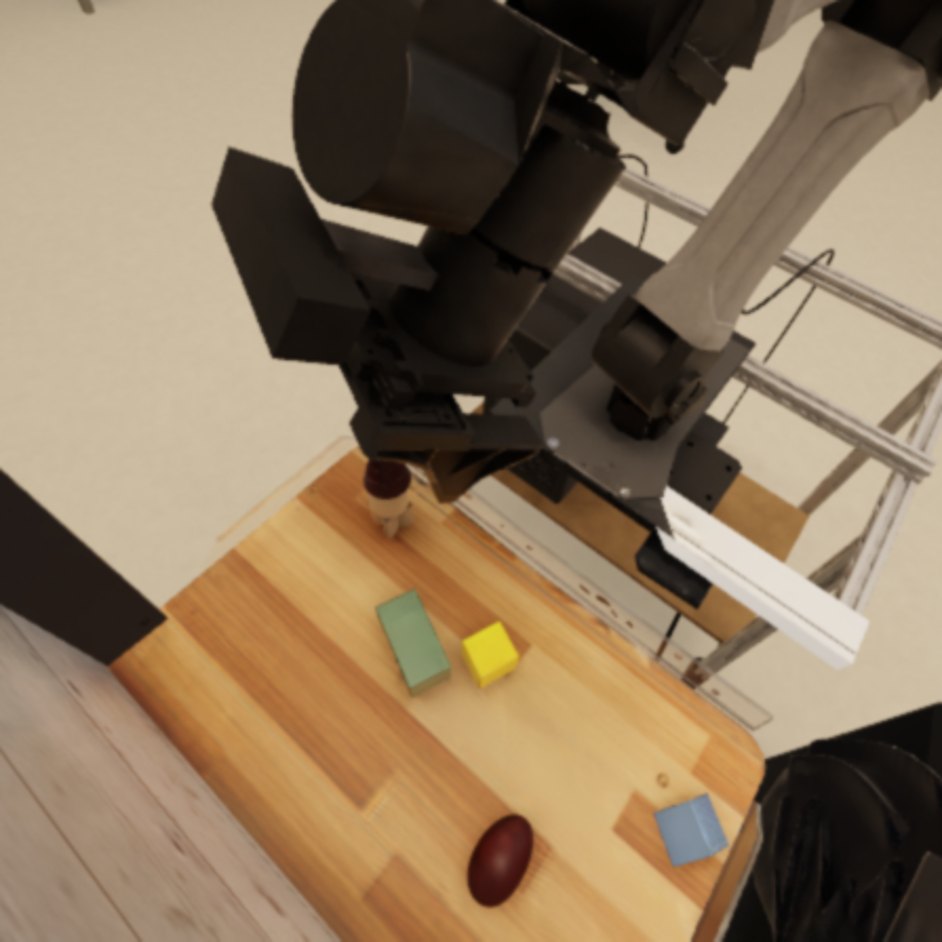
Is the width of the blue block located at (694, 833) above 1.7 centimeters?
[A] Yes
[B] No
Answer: A
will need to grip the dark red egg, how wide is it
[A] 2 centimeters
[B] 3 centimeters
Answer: B
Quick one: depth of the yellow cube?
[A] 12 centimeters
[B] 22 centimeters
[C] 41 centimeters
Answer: C
